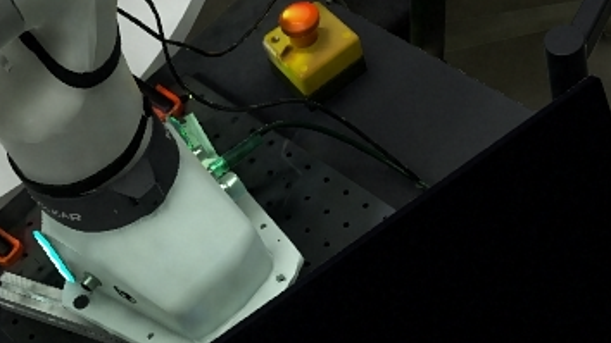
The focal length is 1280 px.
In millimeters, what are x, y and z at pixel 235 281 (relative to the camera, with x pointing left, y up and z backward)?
(57, -90, -1042)

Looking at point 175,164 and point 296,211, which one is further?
point 296,211

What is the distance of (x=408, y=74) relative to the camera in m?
1.242

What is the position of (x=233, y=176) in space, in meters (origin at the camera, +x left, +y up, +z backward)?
(0.060, -0.005, -1.082)

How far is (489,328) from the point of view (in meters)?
0.759

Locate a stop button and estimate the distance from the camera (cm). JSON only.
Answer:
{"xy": [311, 54], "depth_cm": 121.6}

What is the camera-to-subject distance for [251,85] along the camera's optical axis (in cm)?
128.5

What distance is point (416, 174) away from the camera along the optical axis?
45.97 inches

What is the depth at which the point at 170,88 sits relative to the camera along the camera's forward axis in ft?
4.252

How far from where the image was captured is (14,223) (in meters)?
1.255

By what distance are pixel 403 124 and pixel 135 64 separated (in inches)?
14.18

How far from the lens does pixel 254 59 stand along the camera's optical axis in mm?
1305

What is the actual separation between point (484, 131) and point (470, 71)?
3.661ft

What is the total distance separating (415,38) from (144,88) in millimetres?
545

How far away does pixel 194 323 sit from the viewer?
1039 mm

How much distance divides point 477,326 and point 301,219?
0.419m

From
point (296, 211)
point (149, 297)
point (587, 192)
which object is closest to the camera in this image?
point (587, 192)
